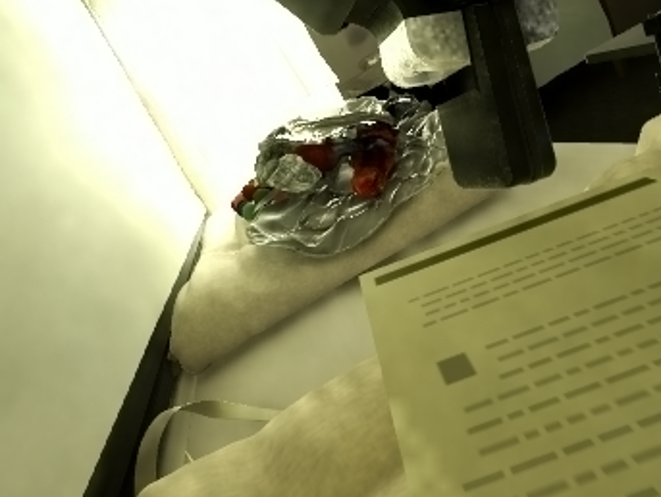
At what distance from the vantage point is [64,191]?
0.33m

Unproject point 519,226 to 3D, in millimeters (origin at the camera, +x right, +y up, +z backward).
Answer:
(80, 12, -157)

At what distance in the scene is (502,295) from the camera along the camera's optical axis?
0.13 meters

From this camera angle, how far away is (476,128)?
0.07 metres

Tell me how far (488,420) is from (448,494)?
0.059 feet

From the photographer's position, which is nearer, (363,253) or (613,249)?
(613,249)

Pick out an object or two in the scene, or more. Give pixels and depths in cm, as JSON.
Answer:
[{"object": "cream cushion", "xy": [205, 330], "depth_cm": 37.7}]

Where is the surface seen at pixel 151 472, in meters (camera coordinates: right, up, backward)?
(-0.090, -0.107, -0.225)

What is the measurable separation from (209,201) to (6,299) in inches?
29.89

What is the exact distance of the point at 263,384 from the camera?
1.100ft

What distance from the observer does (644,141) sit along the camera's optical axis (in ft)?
0.73

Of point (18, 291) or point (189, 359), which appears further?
point (189, 359)

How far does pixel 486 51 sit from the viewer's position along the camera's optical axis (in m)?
0.07

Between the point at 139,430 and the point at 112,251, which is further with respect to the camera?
the point at 112,251

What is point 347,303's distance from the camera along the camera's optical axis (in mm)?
369

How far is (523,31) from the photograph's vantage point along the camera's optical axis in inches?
2.75

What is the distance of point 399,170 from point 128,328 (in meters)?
0.29

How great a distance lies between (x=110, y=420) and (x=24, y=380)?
0.06 meters
